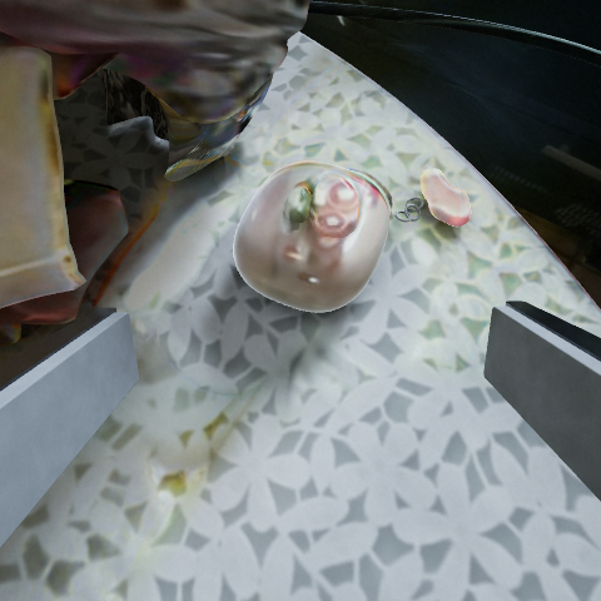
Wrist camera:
The true width of the rounded pinkish trinket is 2.0 inches.
The scene depth at the rounded pinkish trinket is 4.9 inches.
